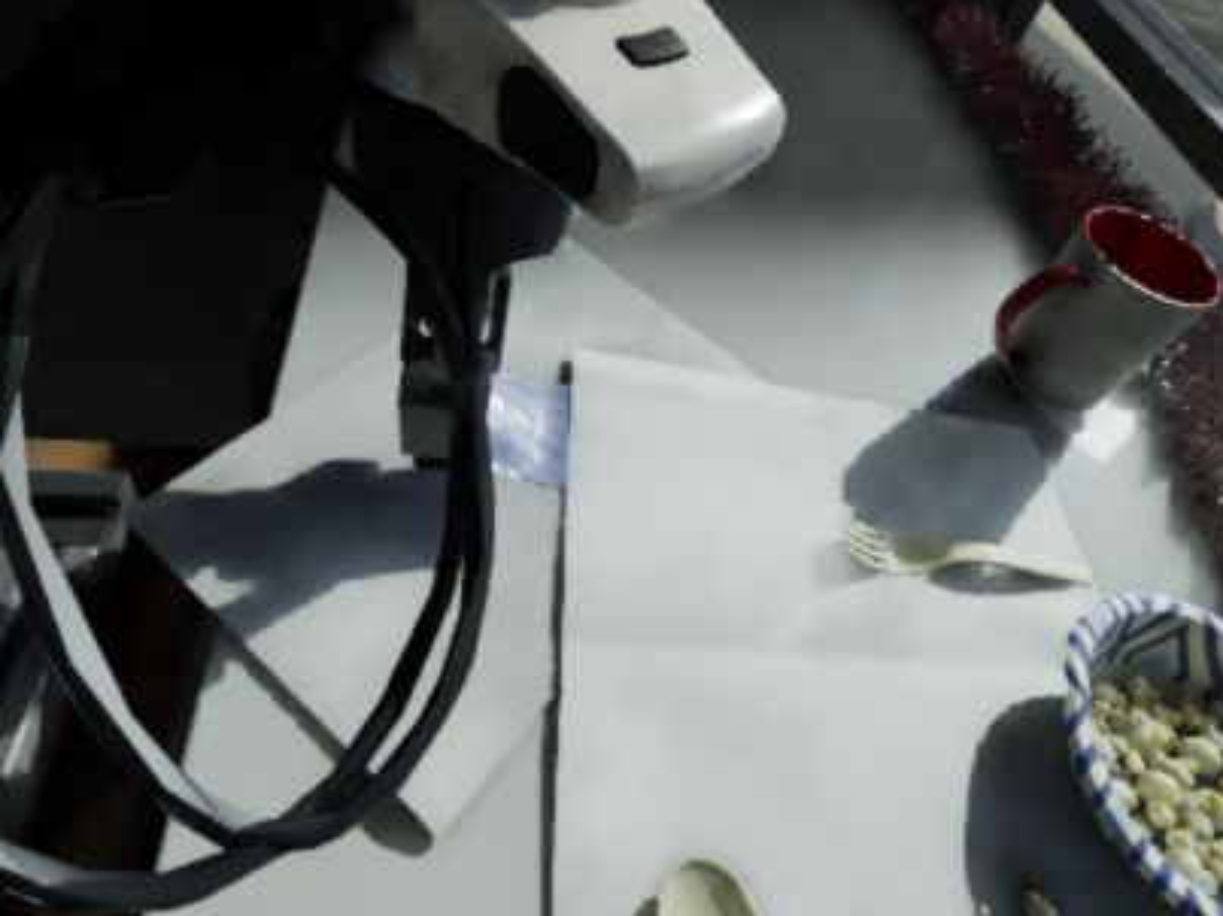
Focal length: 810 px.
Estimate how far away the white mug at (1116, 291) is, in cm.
49.0
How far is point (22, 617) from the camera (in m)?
0.324
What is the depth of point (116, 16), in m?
0.178
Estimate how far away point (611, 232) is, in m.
0.528
